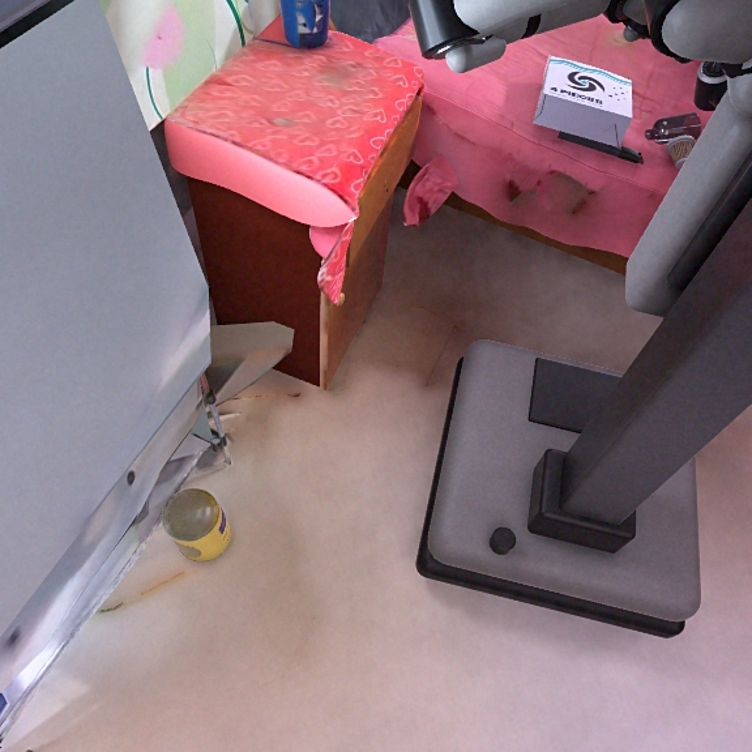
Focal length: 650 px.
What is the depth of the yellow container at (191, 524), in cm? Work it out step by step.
Real span ≈ 9.3 cm
Opposite edges: (174, 541), (220, 507)
Span in pixels = sqrt((220 - 174)^2 + (541 - 507)^2) = 57 px
Distance = focal length * real span / span in pixels = 650 * 9.3 / 57 = 106.1 cm
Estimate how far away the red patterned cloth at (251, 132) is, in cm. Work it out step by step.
Real span ≈ 31.7 cm
Opposite edges: (180, 104), (366, 179)
Span in pixels = sqrt((366 - 180)^2 + (179 - 104)^2) = 201 px
Distance = focal length * real span / span in pixels = 650 * 31.7 / 201 = 102.5 cm
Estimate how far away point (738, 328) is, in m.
0.638
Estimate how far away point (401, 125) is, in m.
1.119
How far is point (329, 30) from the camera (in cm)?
116.4
